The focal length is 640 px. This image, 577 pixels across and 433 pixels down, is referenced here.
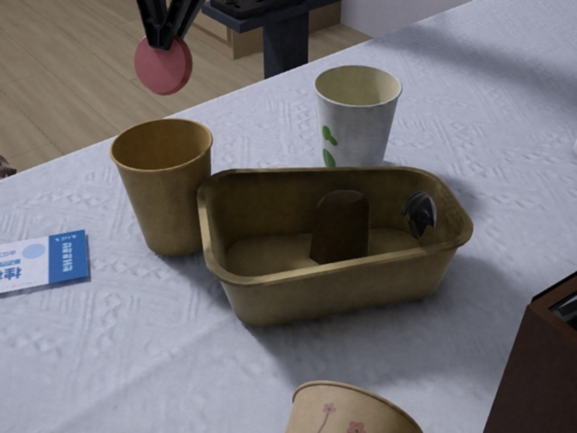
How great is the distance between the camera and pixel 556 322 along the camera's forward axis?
13.6 centimetres

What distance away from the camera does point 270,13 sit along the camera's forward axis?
78.5 centimetres

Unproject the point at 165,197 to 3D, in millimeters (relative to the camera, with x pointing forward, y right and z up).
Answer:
(431, -83, 13)

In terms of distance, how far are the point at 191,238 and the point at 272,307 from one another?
9.6 centimetres

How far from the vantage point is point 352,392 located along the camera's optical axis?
0.989ft

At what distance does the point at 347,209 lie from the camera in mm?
429

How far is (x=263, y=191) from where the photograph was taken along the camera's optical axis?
46.0cm

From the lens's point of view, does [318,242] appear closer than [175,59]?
No

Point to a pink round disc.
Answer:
(149, 69)

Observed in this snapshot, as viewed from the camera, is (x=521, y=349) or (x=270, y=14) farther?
(x=270, y=14)

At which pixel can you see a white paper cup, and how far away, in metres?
(361,92), 0.547 metres

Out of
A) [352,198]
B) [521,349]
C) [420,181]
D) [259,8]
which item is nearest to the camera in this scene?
[521,349]

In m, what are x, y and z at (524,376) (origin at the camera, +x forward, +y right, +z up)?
(0.149, 0.055, -0.037)

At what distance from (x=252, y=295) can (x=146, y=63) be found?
166 mm

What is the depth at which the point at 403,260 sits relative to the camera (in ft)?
1.30

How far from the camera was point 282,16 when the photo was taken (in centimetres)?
79.5

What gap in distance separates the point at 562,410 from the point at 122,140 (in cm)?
37.4

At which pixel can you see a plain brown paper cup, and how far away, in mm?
(162, 182), 422 mm

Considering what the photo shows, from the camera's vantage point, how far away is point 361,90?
1.791 feet

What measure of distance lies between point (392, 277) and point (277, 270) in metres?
0.09
